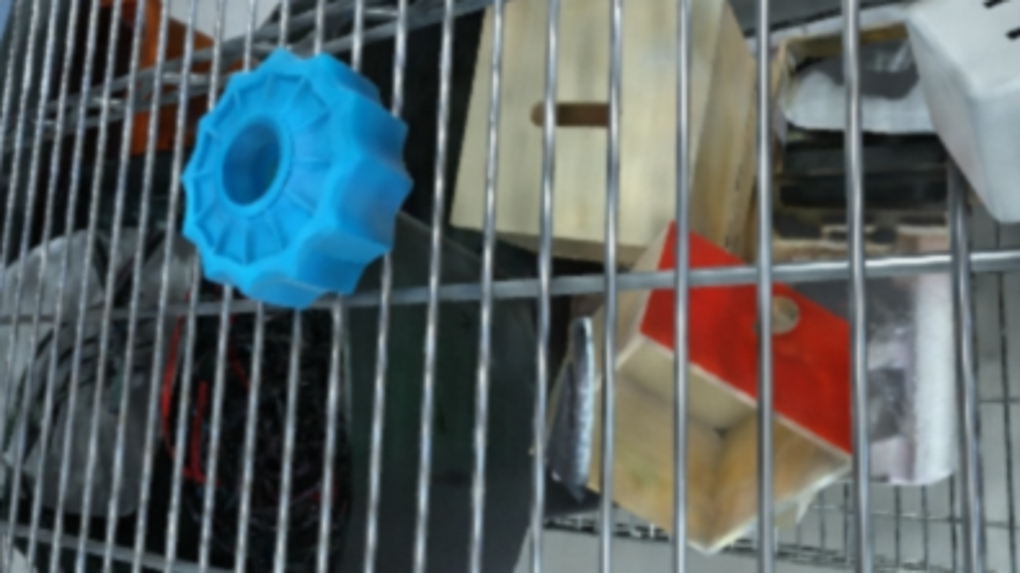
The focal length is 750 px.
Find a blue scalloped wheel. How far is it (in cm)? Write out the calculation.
Location: (290, 163)
Edges: (257, 299), (337, 59)
Size in pixels = √((337 - 257)² + (299 - 59)²) = 253 px
Real size ≈ 8.0 cm
Distance from the camera = focal length · real size / size in pixels = 750 · 8.0 / 253 = 23.7 cm
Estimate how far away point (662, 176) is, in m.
0.421
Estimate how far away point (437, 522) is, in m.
0.444
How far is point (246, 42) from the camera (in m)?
0.309
